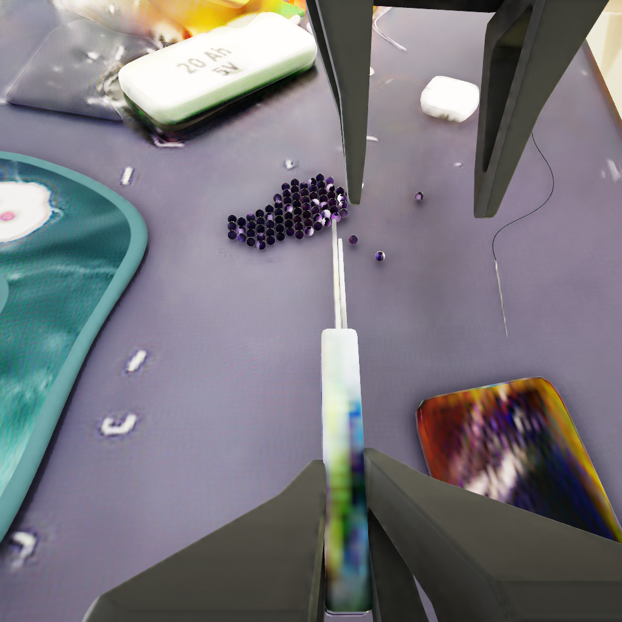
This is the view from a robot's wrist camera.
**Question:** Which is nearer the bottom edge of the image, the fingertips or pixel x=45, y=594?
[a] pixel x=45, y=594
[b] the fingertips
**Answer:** a

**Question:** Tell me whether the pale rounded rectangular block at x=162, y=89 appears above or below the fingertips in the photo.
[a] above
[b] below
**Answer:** a

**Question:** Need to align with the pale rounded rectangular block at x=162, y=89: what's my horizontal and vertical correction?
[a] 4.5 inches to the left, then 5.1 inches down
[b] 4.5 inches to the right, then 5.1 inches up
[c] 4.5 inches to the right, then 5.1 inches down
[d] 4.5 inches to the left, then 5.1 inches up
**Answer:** d

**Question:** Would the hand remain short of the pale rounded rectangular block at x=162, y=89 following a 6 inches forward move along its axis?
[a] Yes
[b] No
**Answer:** a

